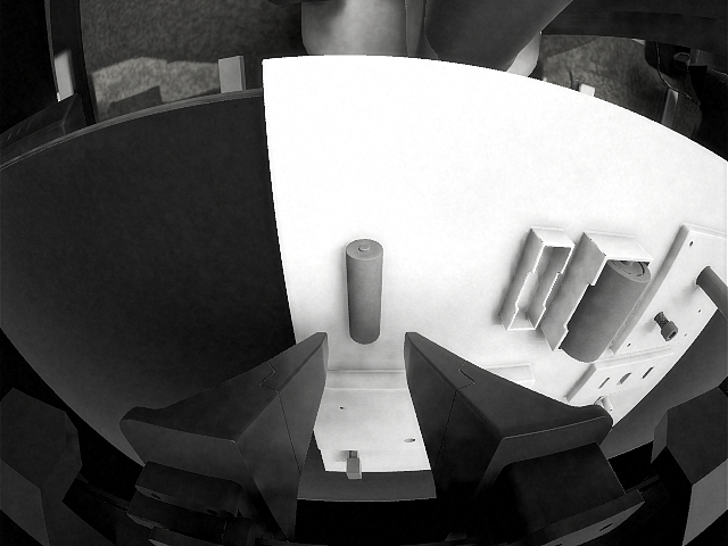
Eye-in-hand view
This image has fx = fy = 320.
Prompt: Say the depth of the large grey cylinder at [626, 283]. (in centimetres) Format: JSON
Response: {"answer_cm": 11.0}

Prompt: Next: the spot at pixel [523, 19] or the spot at pixel [52, 138], which is closer to the camera? Format: JSON
Response: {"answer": "spot at pixel [52, 138]"}

Prompt: Camera distance of the spot at pixel [91, 314] in centimetres? Format: JSON
Response: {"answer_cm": 17.7}

Prompt: Which lies at the greater depth: the spot at pixel [215, 360] or the spot at pixel [72, 192]? Format: JSON
Response: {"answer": "spot at pixel [215, 360]"}

Prompt: Depth of the spot at pixel [572, 58] from the viewer in centimetres? Format: JSON
Response: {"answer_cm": 65.5}

Prompt: I want to know how far the spot at pixel [456, 345] is from the camera. (in centimetres) Format: JSON
Response: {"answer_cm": 17.7}

Prompt: Now find how far the large grey cylinder at [626, 283] is from the spot at pixel [456, 345]. (in centimetres) Format: JSON
Response: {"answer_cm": 9.9}

